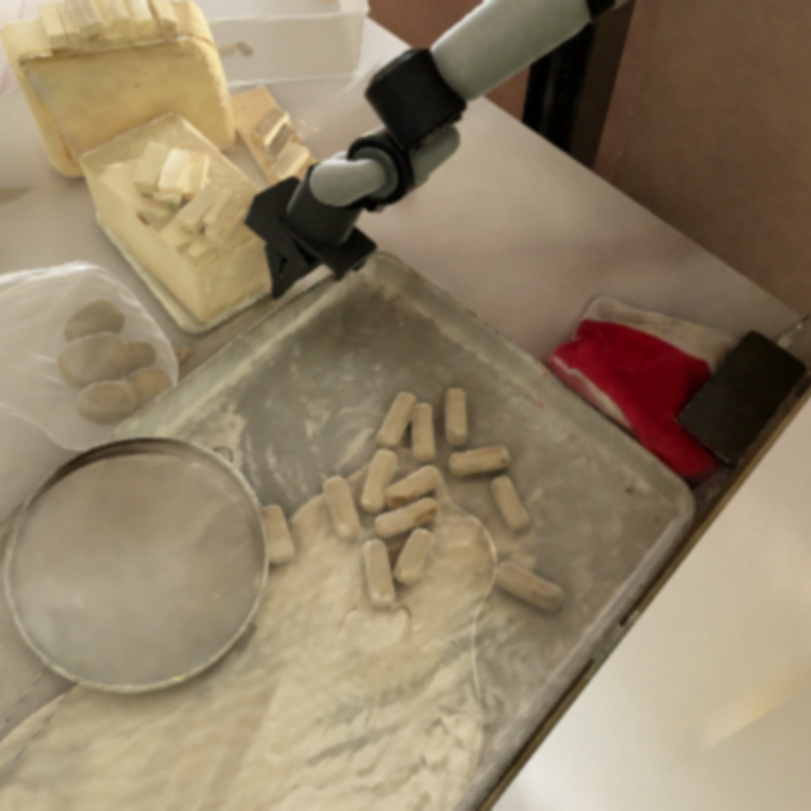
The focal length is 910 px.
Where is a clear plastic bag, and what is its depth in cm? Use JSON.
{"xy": [76, 353], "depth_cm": 75.6}
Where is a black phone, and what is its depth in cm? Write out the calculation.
Position in the image: (755, 367)
Edge pixels: (711, 375), (769, 418)
Size in the image = sqrt((769 - 711)^2 + (418 - 375)^2) = 72 px
True size ≈ 7.0 cm
Depth = focal length * true size / size in the image = 910 * 7.0 / 72 = 88.5 cm
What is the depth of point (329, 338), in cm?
88.4
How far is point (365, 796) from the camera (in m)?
0.680
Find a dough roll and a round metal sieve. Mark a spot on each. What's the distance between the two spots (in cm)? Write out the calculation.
Dough roll: at (351, 526), depth ≈ 76.9 cm
Round metal sieve: at (153, 584), depth ≈ 73.2 cm
Gap across the image ≈ 15.9 cm
Depth gap = 76.9 - 73.2 = 3.7 cm
Distance = sqrt(gap across the image^2 + depth gap^2) = sqrt(15.9^2 + 3.7^2) = 16.3 cm
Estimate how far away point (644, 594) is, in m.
1.595
